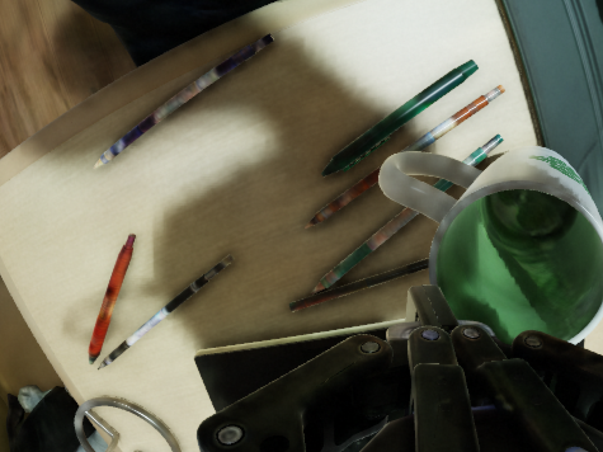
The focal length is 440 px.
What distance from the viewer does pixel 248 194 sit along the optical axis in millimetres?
333

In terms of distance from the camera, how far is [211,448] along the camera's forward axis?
77 mm

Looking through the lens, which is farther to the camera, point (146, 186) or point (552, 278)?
point (146, 186)

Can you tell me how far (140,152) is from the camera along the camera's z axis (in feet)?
1.090

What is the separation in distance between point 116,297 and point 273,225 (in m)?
0.159

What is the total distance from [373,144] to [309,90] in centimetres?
6.0

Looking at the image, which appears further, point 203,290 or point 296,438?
point 203,290

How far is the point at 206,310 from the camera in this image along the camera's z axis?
36.5cm

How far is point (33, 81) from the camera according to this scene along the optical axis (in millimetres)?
1095

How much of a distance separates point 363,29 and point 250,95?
94mm

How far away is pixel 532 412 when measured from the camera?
7.6cm

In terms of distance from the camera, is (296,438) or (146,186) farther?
(146,186)

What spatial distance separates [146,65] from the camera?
318 millimetres

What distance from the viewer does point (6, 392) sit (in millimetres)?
844

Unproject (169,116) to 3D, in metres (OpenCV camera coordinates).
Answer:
(-0.102, -0.085, 0.322)

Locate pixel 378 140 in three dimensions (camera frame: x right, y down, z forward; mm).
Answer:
(53, -61, 300)

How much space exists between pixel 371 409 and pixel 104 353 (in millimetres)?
361
